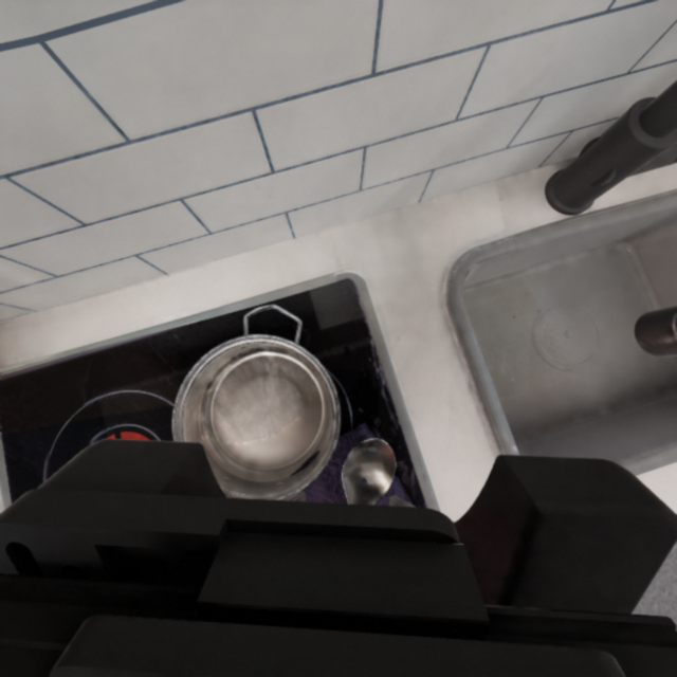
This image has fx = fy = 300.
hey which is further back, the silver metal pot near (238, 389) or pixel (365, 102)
the silver metal pot near (238, 389)
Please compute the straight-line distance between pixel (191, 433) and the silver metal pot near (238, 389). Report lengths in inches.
1.5 in
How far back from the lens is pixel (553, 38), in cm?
12.9 cm
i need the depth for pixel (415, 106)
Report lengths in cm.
14.2 cm
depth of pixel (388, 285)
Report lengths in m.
0.224 m
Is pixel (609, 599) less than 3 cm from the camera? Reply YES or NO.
NO
